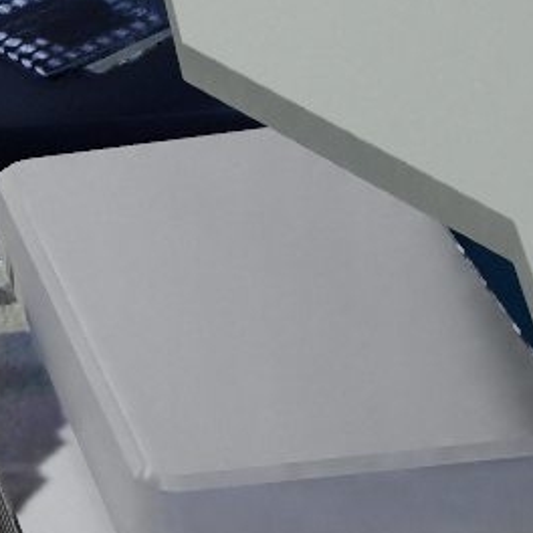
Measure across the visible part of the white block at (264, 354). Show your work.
Real size ≈ 23.1 cm
Endpoints: (52, 383), (512, 322)
Apparent size = √((512 − 52)² + (383 − 322)²) = 464 px
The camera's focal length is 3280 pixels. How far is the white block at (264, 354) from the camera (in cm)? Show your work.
Depth = focal length × real size ÷ apparent size = 3280 × 23.1 ÷ 464 = 163.3 cm
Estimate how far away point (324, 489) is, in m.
1.513
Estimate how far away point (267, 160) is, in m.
1.781
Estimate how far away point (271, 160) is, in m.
1.781
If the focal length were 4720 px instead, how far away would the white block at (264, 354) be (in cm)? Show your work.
Depth = focal length × real size ÷ apparent size = 4720 × 23.1 ÷ 464 = 235.0 cm
